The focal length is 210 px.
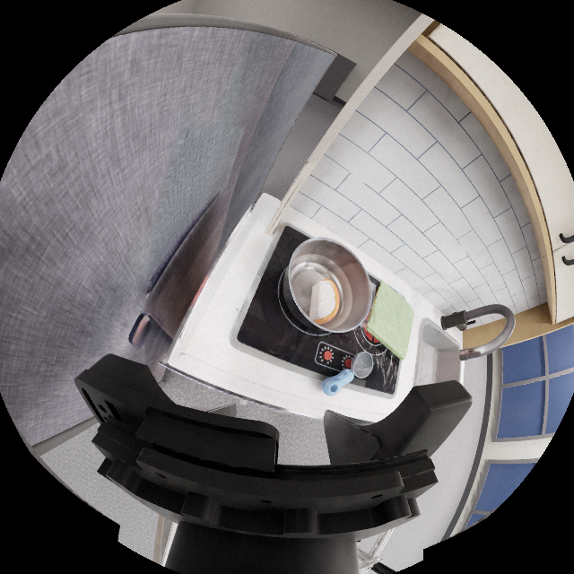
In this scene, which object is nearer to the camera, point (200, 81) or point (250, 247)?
point (200, 81)

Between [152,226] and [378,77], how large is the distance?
248 millimetres

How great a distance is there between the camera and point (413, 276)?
368mm

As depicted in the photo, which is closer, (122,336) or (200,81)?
(200,81)

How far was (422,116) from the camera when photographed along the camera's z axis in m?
0.139

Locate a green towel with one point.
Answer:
(390,321)

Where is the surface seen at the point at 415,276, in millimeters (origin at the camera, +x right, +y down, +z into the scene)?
(256, -21, 365)

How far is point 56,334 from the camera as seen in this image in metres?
0.083

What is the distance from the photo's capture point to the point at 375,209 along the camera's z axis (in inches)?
10.90

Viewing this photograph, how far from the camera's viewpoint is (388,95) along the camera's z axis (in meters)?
0.136

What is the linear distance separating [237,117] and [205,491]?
1.097ft

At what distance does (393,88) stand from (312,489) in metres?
0.279

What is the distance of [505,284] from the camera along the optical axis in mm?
266

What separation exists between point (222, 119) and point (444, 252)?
0.385 metres

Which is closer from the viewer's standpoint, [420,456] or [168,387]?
[420,456]

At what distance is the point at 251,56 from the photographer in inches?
4.84

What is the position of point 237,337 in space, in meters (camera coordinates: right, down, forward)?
(-0.055, 0.056, 0.223)

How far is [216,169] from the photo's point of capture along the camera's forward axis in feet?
0.910
